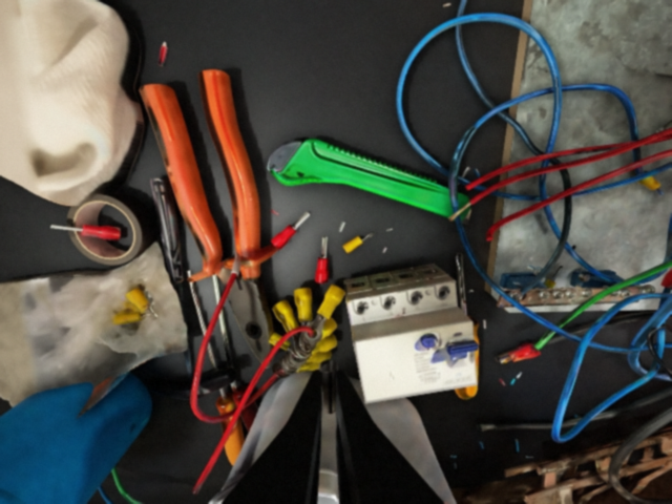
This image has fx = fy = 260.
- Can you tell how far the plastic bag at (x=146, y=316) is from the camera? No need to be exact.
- about 21 cm
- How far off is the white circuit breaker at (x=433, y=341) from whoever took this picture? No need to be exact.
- about 16 cm
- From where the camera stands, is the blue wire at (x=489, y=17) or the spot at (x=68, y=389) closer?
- the blue wire at (x=489, y=17)
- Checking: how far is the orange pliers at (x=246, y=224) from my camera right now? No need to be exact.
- about 19 cm
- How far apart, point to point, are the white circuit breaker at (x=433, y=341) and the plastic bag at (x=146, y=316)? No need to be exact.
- about 22 cm
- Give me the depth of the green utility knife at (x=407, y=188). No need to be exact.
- about 19 cm
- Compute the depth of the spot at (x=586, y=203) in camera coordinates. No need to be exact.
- about 20 cm
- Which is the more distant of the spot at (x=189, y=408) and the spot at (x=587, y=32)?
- the spot at (x=189, y=408)
